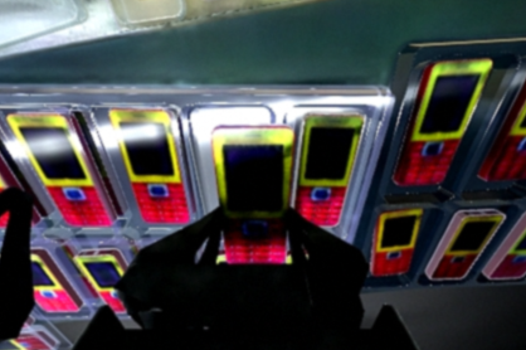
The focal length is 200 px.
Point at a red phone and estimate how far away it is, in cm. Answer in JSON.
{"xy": [330, 164], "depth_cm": 18.6}
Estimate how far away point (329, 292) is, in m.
0.088
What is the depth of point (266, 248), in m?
0.164
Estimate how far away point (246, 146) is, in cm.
12.2
